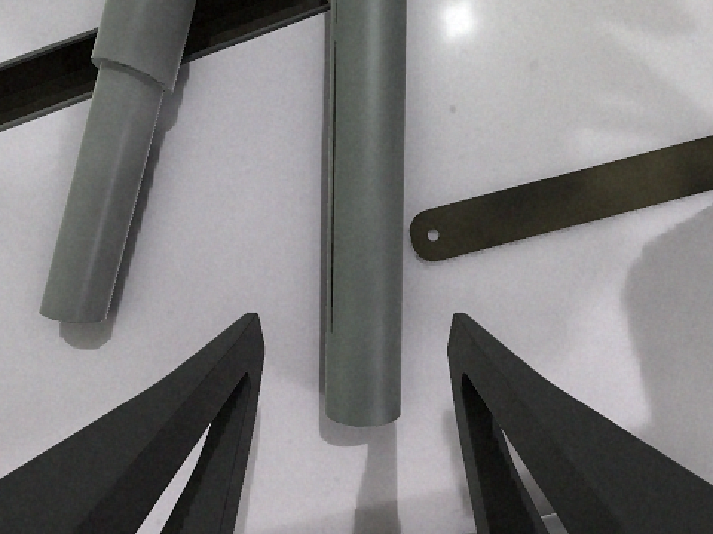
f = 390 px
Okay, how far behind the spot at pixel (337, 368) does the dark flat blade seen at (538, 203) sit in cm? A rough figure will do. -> around 2 centimeters
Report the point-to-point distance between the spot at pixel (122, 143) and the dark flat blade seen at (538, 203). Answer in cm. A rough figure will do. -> around 16 centimeters
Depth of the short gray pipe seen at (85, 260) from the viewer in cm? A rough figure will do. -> around 14 centimeters
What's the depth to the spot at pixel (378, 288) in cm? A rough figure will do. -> around 13 centimeters
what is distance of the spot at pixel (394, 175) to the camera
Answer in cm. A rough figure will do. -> around 13 centimeters
